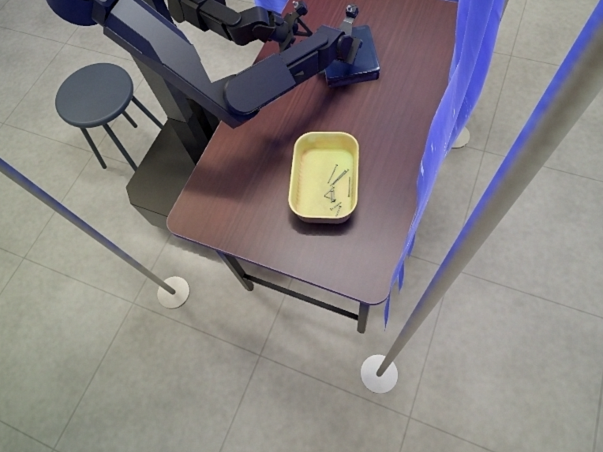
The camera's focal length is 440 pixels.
Question: Report the point-to-point distance between the yellow tray at (315, 172) and the surface at (316, 412). In feet, please. Format: JSON
Answer: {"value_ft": 3.1}

Question: Looking at this photo, is the surface at (316, 412) or the yellow tray at (315, 172) farther from where the picture was taken? Format: JSON
Answer: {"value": "surface at (316, 412)"}

Question: Distance from the surface at (498, 125) to the surface at (47, 333) (feet)? Format: JSON
Answer: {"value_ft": 7.2}

Question: Is the surface at (430, 318) at less than 10 feet from the camera? Format: JSON
Answer: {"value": true}

Question: Please report the distance between the lens and the surface at (563, 351). In feet, please. Format: JSON
Answer: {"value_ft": 5.3}

Question: Can you estimate how far the surface at (109, 370) is from the surface at (430, 318) (feet)? Format: JSON
Answer: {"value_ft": 4.3}

Question: What depth does the camera see the surface at (308, 367) at (feet)? Format: JSON
Answer: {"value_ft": 5.5}

